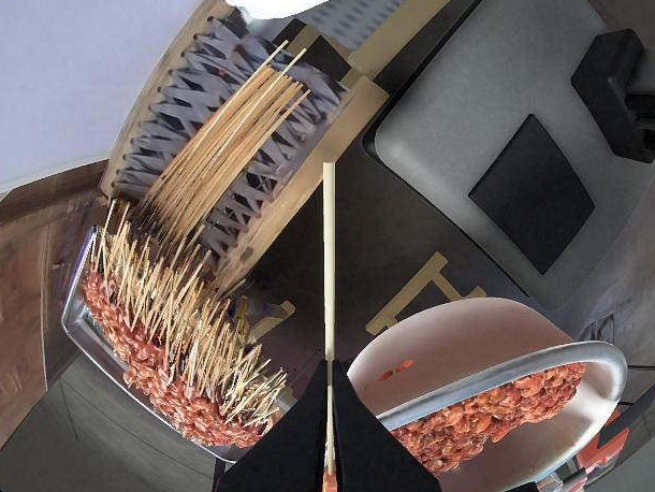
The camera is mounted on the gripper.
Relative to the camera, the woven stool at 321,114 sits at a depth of 261 mm.
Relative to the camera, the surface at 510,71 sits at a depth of 259 mm.
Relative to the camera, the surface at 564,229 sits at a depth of 324 mm.
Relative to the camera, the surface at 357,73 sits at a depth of 430 mm.
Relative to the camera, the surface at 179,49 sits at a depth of 231 mm.
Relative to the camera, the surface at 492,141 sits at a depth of 299 mm.
